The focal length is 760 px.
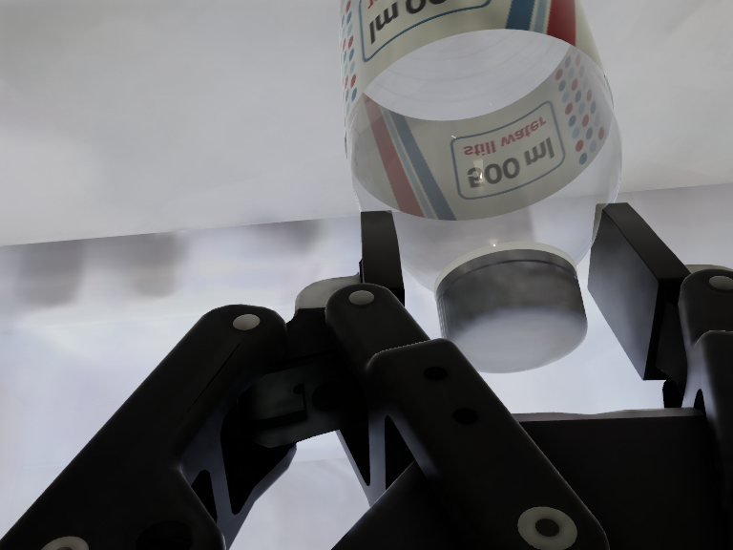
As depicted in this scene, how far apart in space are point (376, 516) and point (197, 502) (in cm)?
2.0

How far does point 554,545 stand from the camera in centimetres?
7.0

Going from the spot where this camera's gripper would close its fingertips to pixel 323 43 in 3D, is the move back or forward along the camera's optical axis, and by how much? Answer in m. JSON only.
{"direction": "forward", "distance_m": 0.156}

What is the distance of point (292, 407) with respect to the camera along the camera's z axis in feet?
0.386

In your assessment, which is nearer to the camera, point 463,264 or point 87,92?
point 463,264

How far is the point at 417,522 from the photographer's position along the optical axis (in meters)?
0.082

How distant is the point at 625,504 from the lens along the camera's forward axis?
0.274ft

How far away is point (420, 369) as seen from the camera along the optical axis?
9.7 cm

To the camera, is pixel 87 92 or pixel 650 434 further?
pixel 87 92

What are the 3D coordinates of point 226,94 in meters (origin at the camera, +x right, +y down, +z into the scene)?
(-0.064, -0.082, 0.347)

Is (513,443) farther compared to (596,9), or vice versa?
(596,9)

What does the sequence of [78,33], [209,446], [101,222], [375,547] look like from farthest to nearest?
[101,222]
[78,33]
[209,446]
[375,547]

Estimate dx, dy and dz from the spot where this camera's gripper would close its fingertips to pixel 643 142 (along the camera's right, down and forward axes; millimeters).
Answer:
(114, -60, 217)

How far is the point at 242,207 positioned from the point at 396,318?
1.012ft

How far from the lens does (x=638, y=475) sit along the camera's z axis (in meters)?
0.088

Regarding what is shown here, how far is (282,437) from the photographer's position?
0.120 m

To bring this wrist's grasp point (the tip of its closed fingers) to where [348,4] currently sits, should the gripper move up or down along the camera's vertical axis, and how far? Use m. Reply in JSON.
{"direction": "up", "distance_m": 0.061}

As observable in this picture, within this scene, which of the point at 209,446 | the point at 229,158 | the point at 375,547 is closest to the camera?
the point at 375,547

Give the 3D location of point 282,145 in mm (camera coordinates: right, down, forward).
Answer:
(-42, -64, 376)

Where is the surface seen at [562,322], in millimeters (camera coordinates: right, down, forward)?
(38, 9, 146)

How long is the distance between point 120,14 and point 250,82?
6.1 centimetres

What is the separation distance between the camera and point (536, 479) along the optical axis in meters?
0.079

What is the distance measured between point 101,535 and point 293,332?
0.051 meters

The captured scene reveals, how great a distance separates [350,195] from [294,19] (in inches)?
4.53

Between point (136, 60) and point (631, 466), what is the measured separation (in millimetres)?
296

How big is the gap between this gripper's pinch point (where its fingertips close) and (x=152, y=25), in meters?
0.208

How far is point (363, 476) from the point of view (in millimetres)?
118
